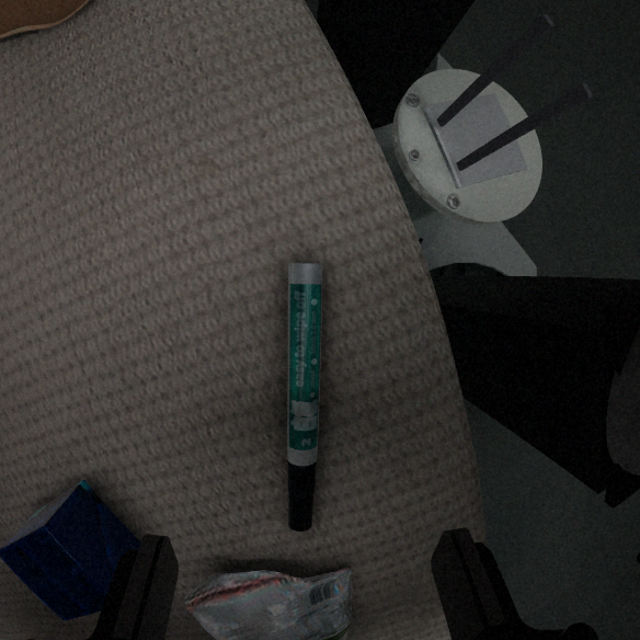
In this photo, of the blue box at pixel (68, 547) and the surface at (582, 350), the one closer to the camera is the blue box at pixel (68, 547).
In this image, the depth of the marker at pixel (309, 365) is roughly 17.8 cm.
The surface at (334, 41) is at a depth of 47.1 cm.
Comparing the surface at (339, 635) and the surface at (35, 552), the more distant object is the surface at (339, 635).
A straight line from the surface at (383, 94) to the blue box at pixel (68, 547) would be 73.0 cm long.
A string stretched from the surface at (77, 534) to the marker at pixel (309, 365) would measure 16.1 cm.
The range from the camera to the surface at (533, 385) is 31.7 cm.
